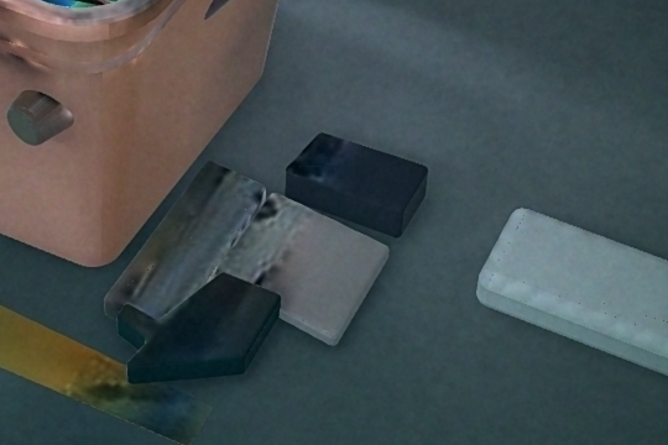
Could a parallel gripper set to 0.3 feet close around the black adapter at pixel [355, 182]? Yes or no?
Yes.
Looking at this photo, what's the depth of the black adapter at pixel [355, 182]?
Around 5.0 feet.
What length does the black adapter at pixel [355, 182] have?
Around 0.3 feet.
distance the black adapter at pixel [355, 182] and the black angular slab at pixel [208, 324]
Around 0.5 feet.
